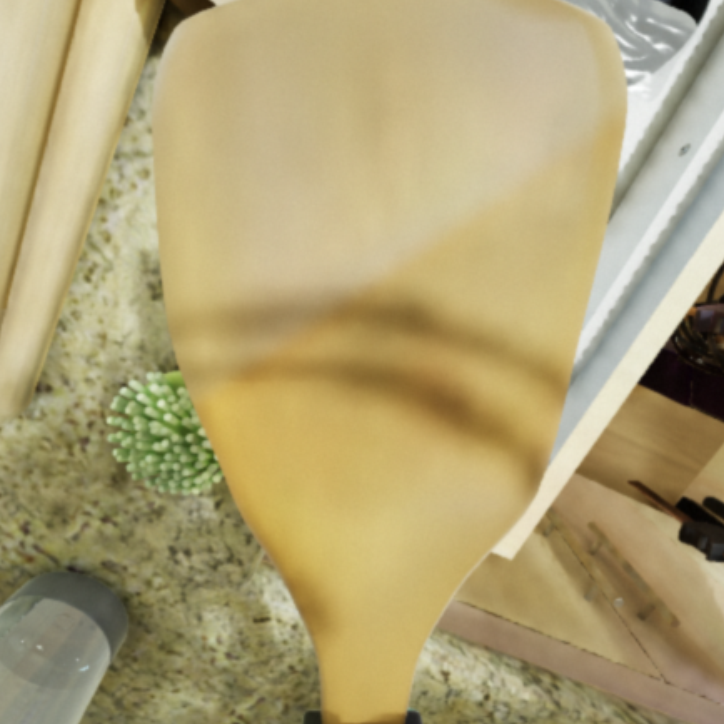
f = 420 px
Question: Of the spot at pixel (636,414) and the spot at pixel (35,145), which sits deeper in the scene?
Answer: The farther one is the spot at pixel (636,414).

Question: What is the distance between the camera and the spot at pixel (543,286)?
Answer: Roughly 7.5cm from the viewpoint.

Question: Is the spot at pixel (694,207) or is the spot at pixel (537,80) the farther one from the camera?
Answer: The farther one is the spot at pixel (694,207).

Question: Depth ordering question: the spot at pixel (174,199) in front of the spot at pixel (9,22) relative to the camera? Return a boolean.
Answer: true

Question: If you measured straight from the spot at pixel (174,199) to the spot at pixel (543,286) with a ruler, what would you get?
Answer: That's roughly 6.3cm.

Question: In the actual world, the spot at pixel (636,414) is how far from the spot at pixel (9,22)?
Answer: approx 134.4cm

